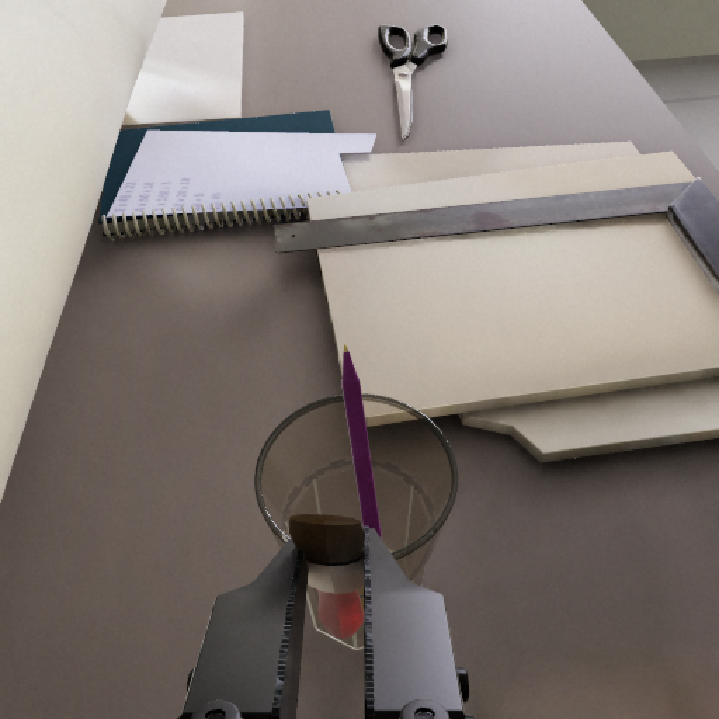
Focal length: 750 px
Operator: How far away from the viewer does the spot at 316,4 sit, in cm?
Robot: It's roughly 94.0 cm from the lens.
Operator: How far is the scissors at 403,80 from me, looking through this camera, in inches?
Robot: About 31.1 in.
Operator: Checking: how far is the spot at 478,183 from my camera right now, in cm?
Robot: It's roughly 63.4 cm from the lens.
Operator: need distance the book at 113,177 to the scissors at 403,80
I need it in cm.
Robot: That's roughly 32.3 cm.
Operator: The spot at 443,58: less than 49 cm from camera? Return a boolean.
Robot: false
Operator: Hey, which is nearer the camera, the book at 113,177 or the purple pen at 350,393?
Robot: Should be the purple pen.
